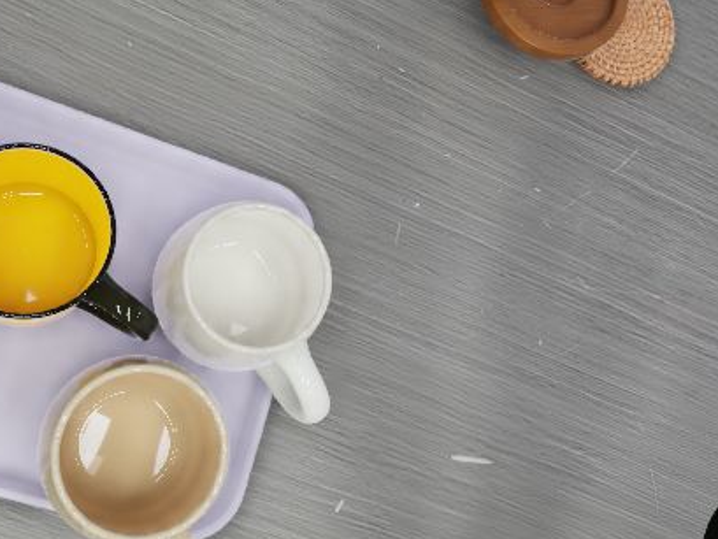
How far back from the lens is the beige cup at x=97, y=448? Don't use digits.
Fifty-one centimetres.
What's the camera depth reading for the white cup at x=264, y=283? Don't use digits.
Fifty-six centimetres.
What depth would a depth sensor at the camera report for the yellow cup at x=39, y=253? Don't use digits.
Fifty-one centimetres.
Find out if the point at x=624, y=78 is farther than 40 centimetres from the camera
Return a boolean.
True
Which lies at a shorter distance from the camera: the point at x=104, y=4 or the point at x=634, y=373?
The point at x=104, y=4.
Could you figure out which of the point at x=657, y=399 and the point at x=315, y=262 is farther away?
The point at x=657, y=399.
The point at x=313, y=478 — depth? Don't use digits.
Fifty-six centimetres.
